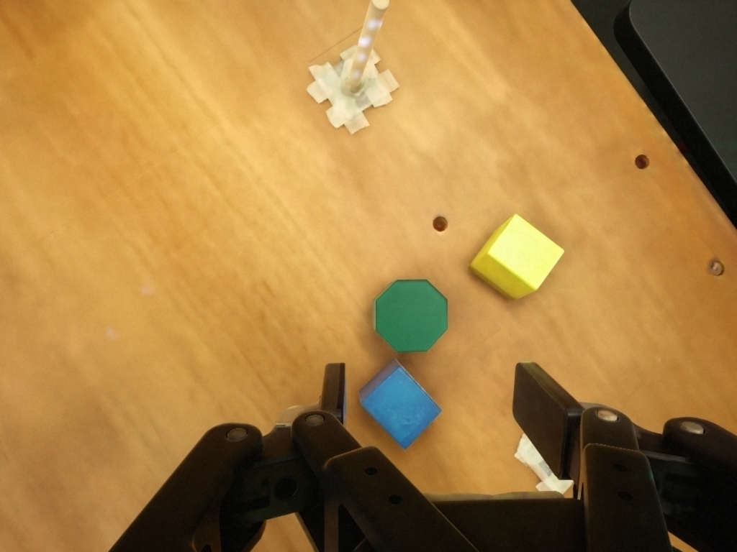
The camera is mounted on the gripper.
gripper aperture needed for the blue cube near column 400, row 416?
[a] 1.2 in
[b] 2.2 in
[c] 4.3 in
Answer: a
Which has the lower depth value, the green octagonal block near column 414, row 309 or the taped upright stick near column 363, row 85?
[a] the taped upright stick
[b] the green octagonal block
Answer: b
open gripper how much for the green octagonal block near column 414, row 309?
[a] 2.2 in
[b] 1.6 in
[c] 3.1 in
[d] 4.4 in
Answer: b
